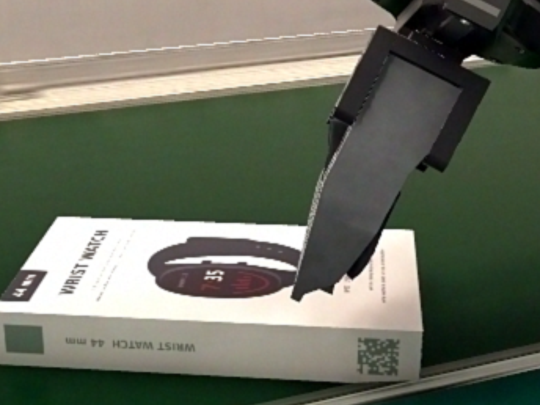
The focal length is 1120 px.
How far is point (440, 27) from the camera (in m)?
0.331
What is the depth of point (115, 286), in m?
0.446
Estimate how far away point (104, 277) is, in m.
0.454
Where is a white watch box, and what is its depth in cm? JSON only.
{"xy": [126, 316], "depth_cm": 42.1}
